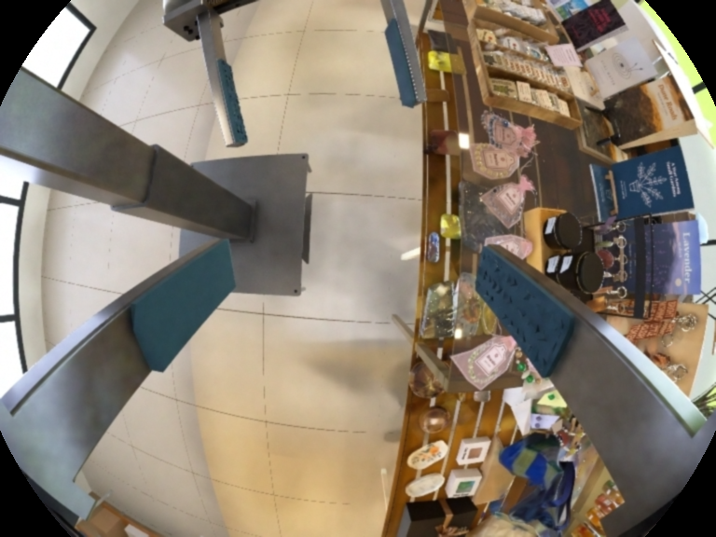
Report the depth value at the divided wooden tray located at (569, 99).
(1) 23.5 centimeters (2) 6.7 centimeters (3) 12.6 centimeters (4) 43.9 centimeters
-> (4)
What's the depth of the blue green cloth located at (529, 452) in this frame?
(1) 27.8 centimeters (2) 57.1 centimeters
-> (2)
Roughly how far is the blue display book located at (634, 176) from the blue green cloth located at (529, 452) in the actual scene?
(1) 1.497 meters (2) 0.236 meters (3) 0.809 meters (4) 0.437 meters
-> (3)
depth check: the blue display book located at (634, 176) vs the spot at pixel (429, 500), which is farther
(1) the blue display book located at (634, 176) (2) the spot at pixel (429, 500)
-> (2)
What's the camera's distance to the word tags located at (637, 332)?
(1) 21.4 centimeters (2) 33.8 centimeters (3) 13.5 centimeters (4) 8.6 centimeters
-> (2)
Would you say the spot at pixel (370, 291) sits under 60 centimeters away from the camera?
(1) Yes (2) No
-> (2)
